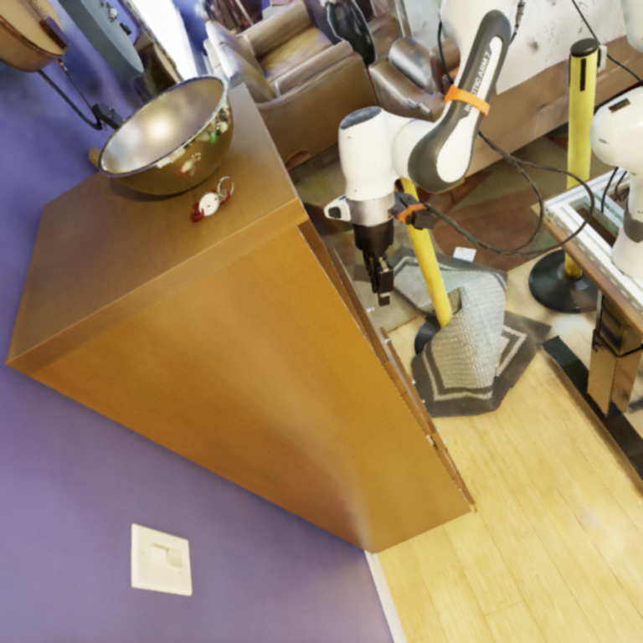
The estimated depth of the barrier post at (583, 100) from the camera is 4.1 ft.
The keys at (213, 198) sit 1.8 ft from the camera.
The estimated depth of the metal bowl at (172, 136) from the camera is 2.2 ft.
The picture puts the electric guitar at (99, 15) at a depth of 3.8 ft.
